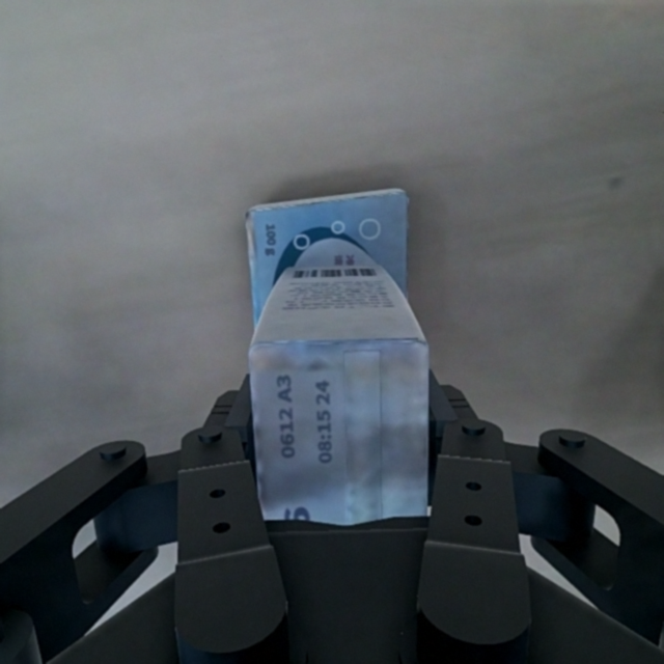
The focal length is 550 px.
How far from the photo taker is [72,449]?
0.273 meters

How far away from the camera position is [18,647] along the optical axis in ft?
0.242

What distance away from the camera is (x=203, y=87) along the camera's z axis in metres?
0.226

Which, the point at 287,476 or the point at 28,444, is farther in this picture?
the point at 28,444

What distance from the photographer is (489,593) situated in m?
0.061

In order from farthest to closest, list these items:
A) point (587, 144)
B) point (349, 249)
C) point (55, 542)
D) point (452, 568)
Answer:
point (587, 144)
point (349, 249)
point (55, 542)
point (452, 568)

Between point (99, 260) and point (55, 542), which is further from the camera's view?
point (99, 260)

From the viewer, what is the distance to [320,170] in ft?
0.773

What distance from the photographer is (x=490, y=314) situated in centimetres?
25.4

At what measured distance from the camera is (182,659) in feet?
0.188

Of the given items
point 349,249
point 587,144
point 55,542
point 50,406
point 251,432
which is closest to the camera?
point 55,542

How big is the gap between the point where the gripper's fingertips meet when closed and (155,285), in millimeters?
132

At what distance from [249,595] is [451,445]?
0.058 meters

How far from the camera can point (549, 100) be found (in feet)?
0.749

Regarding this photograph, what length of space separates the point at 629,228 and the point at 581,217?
22mm

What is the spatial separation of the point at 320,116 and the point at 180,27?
0.065 m

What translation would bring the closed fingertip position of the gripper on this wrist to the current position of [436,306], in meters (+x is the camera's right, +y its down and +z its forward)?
(0.046, -0.034, 0.097)

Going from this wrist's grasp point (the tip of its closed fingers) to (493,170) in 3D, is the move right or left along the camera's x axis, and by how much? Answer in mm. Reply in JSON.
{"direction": "right", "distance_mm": 67}

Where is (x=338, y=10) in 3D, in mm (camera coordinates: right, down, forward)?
(3, -127, 218)

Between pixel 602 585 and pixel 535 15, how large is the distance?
212 millimetres

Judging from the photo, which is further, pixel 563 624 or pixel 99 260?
pixel 99 260

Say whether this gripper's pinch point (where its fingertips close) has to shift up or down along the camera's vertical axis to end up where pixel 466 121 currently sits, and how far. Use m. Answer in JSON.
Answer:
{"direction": "up", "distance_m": 0.110}

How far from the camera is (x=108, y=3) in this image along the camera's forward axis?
217mm

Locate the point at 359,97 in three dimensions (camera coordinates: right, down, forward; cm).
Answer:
(1.1, -9.7, 22.7)

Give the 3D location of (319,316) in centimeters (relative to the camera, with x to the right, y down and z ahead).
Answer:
(-0.3, -0.4, 13.5)

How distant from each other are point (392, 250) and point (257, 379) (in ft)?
0.355

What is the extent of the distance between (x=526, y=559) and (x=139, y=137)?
0.281 meters
